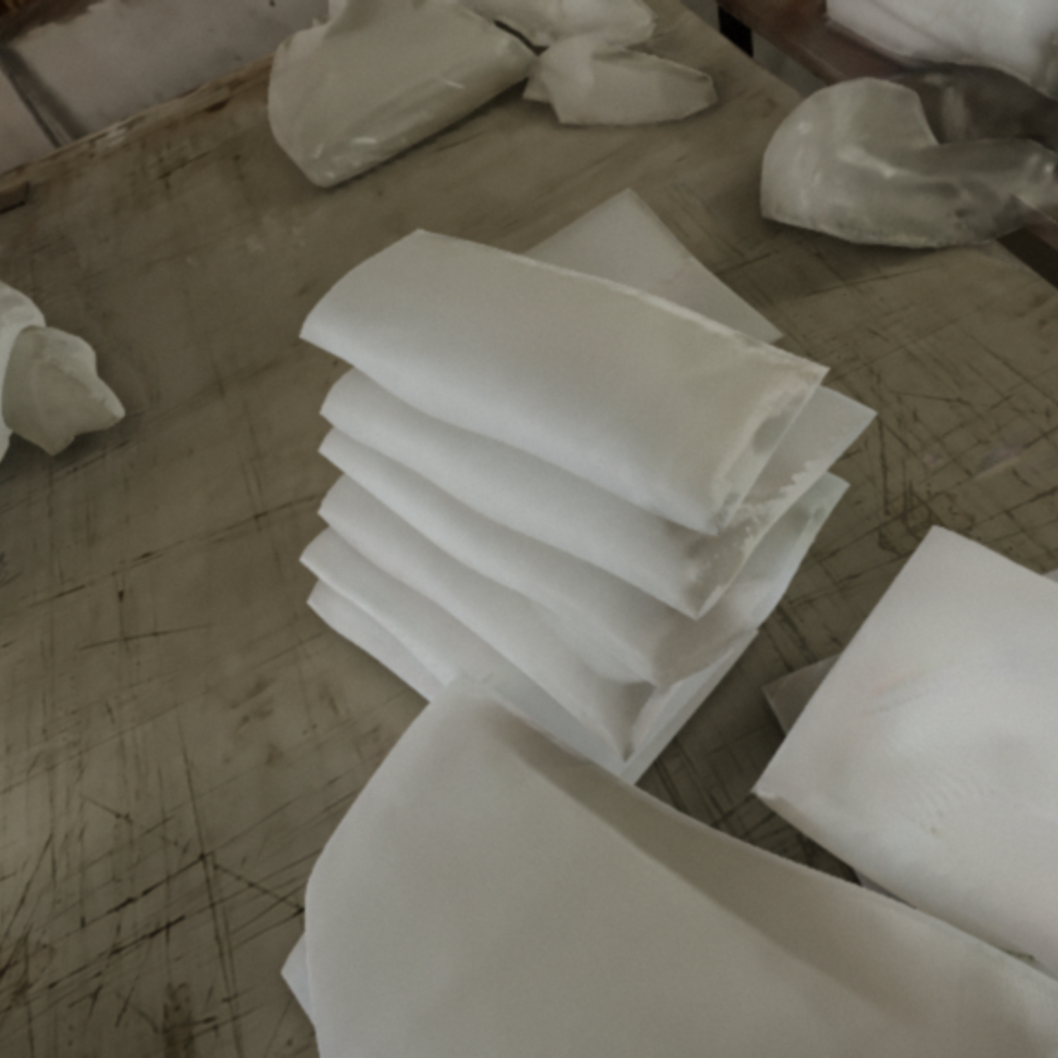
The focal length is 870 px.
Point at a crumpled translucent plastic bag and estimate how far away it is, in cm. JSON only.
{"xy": [847, 158], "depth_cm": 80.2}
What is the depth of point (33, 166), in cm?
145.6
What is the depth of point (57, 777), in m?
0.74
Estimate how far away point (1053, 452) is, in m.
0.69
